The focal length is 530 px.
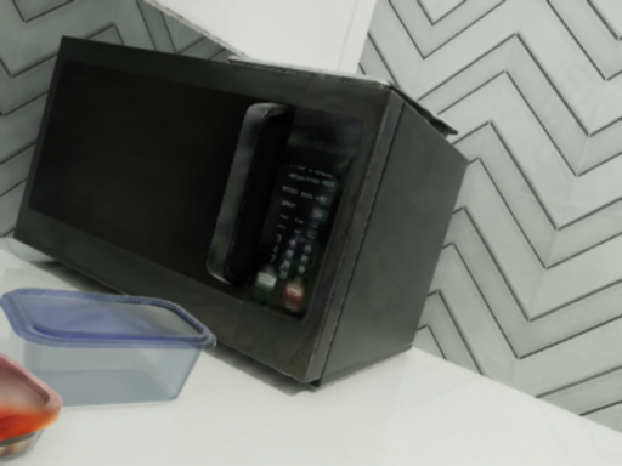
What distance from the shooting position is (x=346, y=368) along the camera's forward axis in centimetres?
62.4

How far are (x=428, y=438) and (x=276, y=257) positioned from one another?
0.796 ft

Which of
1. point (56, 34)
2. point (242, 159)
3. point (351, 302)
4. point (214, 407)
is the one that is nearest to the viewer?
point (214, 407)

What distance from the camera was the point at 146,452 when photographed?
375 mm

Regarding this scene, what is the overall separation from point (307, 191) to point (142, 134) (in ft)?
0.84

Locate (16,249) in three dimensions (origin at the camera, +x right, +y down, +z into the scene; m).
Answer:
(-0.458, 0.026, 0.819)

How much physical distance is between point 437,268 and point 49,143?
63.7 centimetres

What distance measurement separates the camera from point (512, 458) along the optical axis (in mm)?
548

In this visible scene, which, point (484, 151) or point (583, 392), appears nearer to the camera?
point (583, 392)

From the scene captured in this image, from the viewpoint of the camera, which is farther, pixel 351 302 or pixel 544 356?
pixel 544 356

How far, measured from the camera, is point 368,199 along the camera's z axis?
0.54m

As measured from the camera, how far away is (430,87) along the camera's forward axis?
36.56 inches

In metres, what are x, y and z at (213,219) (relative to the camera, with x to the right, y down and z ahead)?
(-0.113, -0.016, 0.605)

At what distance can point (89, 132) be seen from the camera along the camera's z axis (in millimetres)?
715

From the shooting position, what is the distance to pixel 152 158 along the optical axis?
65.7 cm

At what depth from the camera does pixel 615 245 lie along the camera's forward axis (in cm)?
76.6

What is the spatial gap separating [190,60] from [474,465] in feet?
1.79

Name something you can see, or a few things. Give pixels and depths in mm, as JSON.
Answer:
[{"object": "black microwave", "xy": [228, 188], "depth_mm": 548}]
